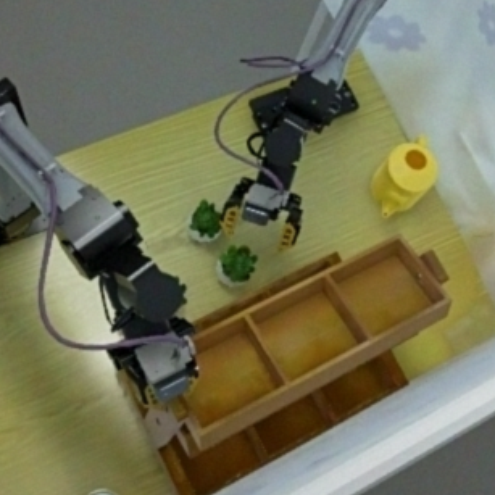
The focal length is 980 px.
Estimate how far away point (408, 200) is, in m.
1.75
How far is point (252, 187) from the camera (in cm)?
149.2
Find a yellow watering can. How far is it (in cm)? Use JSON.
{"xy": [391, 179], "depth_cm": 171.1}
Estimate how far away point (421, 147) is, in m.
1.74
